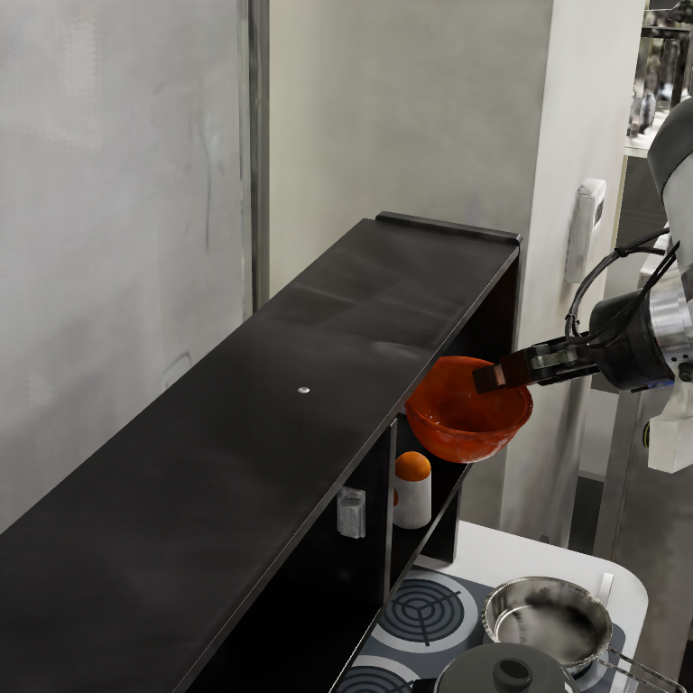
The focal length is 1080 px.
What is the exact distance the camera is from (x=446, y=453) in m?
0.872

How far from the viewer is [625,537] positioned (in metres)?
1.454

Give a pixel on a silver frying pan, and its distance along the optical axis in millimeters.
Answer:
(539, 617), 1056 millimeters

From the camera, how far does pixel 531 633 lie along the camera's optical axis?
1038 mm

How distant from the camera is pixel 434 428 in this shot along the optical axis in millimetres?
850

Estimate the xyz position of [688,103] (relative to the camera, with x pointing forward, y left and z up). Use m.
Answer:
(0.691, -0.219, 0.155)

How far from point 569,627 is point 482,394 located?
272 millimetres

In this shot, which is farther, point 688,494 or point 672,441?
point 688,494

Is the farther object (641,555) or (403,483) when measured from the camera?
(641,555)

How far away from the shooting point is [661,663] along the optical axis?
151.9 centimetres

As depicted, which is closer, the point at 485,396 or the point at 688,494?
the point at 485,396

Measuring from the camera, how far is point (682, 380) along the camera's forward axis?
78.6 cm

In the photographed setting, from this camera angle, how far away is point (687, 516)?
1.400m

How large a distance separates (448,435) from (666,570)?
729 mm

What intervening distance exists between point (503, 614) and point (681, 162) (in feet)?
1.753

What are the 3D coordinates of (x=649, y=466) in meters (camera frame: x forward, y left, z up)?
(0.785, -0.220, -0.087)

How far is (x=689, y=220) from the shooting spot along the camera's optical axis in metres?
0.684

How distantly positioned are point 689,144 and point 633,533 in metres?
0.870
